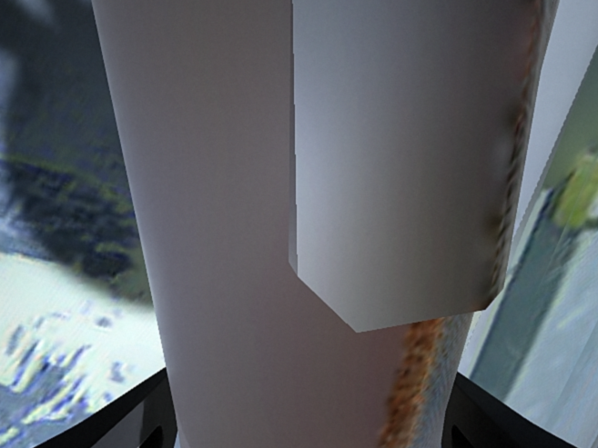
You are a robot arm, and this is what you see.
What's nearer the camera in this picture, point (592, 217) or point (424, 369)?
point (424, 369)
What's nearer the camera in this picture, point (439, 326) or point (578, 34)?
point (439, 326)
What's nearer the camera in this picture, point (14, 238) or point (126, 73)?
point (126, 73)
